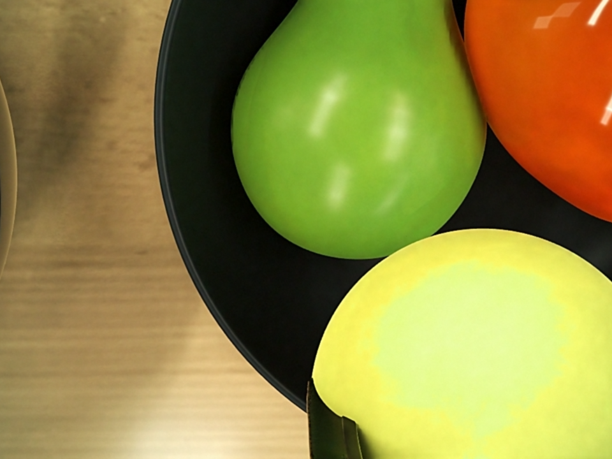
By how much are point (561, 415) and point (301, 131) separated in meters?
0.100

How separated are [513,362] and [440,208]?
0.094 metres

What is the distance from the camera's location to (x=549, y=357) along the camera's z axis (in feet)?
0.424

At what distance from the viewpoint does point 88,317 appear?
0.290 metres

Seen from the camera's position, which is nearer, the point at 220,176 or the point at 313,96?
the point at 313,96

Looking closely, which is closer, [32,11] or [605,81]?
[605,81]

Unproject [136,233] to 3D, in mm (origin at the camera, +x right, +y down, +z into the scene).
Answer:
(-52, 1, 283)

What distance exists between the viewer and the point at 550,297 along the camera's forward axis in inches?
5.31

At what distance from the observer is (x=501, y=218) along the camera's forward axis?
27.3cm

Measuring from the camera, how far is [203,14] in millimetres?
218

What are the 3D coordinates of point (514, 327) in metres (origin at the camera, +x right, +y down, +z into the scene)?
(0.030, 0.014, 0.131)

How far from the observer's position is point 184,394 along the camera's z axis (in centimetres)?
29.3

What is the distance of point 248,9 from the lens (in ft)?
0.783

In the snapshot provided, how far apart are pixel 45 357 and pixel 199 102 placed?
112mm

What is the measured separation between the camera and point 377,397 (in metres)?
0.135

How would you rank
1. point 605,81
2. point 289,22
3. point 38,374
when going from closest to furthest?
point 605,81
point 289,22
point 38,374
